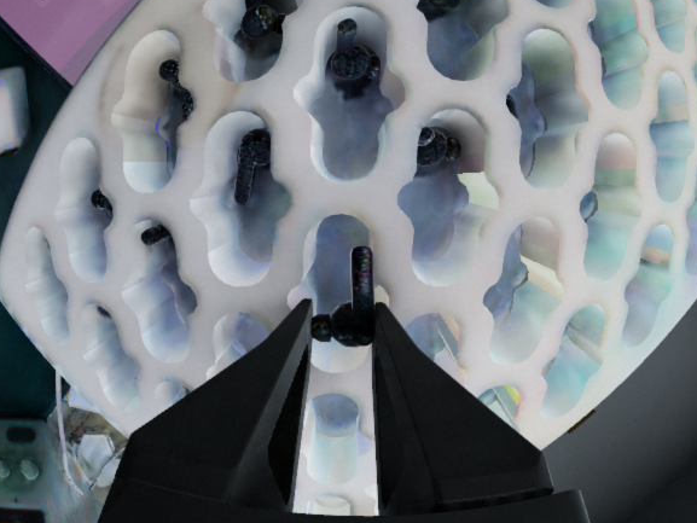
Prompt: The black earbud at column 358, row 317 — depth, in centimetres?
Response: 10.6 centimetres

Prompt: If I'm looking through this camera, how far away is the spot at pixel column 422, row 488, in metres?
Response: 0.045 metres

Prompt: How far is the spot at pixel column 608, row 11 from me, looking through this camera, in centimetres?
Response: 9.7 centimetres

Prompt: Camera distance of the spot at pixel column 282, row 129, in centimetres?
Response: 10.1 centimetres

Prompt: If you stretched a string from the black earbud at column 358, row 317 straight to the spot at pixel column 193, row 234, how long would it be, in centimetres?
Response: 6.0 centimetres

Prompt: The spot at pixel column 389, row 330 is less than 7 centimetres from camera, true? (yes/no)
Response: no

